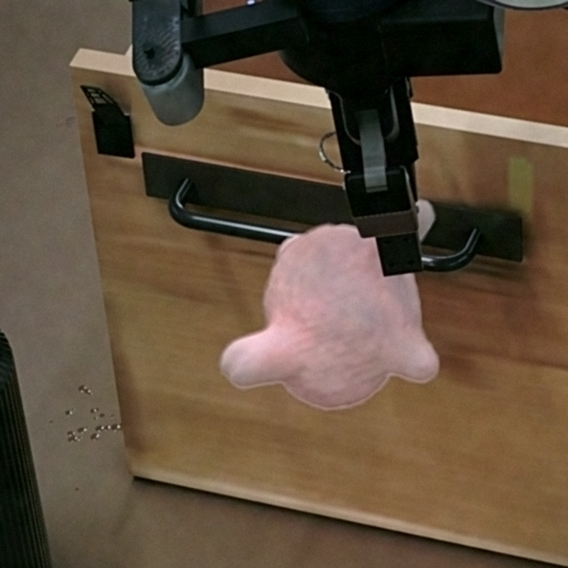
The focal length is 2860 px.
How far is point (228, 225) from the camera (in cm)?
149.3
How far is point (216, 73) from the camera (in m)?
1.486
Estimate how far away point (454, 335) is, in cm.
154.7
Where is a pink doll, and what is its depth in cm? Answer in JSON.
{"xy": [342, 349], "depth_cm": 135.8}
